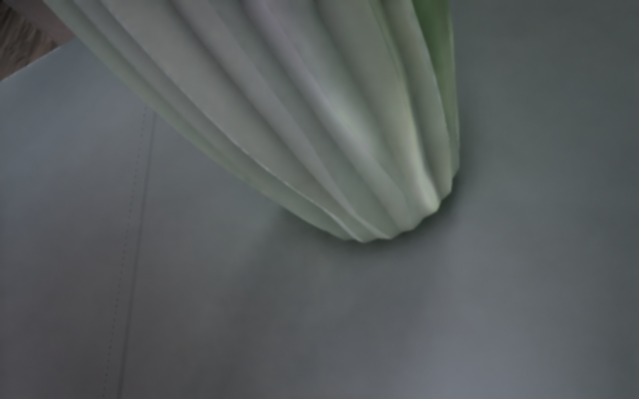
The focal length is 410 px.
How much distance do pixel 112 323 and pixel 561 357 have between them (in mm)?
134

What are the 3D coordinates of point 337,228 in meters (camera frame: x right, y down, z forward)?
(0.005, 0.008, 0.105)

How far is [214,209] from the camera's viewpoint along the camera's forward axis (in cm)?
14.4

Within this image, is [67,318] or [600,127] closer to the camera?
[600,127]

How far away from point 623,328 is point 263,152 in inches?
3.10

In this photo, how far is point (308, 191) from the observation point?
0.256ft

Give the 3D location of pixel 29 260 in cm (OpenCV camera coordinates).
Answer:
(-12.6, 2.7, 17.7)

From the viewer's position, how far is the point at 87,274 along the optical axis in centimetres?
15.7

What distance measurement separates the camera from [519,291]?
9.2cm

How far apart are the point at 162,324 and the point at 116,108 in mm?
124

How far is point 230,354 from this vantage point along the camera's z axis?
116 mm

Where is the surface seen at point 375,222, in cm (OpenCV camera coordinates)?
(1.3, 0.5, 9.6)

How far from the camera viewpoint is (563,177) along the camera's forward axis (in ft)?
0.325

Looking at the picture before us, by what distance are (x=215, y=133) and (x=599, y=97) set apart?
9.8 centimetres

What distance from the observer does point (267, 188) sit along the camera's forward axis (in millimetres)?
81

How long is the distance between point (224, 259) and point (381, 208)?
6.2 centimetres

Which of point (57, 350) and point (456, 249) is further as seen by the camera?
point (57, 350)

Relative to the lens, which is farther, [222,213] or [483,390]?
[222,213]

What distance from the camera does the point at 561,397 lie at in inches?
3.17

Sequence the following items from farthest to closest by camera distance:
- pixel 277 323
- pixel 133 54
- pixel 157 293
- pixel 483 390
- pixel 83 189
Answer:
pixel 83 189 → pixel 157 293 → pixel 277 323 → pixel 483 390 → pixel 133 54

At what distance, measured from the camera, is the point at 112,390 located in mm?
128

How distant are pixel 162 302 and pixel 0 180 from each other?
0.156 m

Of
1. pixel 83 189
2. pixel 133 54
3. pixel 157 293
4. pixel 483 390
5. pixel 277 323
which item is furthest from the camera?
pixel 83 189
